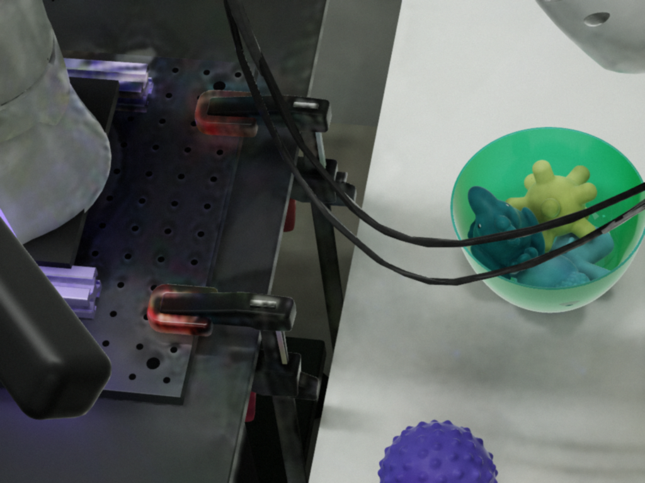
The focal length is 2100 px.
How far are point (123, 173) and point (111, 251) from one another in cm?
7.1

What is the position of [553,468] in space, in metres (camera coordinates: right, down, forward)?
(0.173, 0.170, 1.567)

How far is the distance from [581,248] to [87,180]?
1.272ft

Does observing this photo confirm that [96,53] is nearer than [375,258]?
No

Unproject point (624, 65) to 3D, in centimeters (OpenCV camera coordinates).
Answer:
(16.4, -9.6, 113.6)

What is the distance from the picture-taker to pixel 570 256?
1.62 meters

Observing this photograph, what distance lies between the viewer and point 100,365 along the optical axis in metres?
0.78

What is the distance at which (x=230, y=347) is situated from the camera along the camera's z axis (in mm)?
1524

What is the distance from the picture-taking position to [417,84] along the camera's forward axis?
1781mm

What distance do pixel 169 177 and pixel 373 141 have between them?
36.77 inches

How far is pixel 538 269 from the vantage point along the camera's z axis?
5.269 feet

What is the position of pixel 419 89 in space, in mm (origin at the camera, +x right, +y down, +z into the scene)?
(82, -129, 1777)

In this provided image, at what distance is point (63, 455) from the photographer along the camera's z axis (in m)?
1.49

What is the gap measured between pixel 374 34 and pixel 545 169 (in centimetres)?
78.6

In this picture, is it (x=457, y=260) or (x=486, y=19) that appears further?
(x=486, y=19)

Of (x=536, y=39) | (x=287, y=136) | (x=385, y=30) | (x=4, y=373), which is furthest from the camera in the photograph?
(x=385, y=30)

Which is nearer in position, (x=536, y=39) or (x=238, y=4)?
(x=238, y=4)

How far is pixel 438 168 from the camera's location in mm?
1730

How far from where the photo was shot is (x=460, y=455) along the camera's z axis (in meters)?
1.46

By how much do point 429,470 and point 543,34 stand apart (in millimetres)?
498

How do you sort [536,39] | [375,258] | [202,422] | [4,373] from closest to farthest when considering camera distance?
1. [4,373]
2. [375,258]
3. [202,422]
4. [536,39]

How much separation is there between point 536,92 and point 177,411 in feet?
1.51

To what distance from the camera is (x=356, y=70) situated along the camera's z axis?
96.06 inches
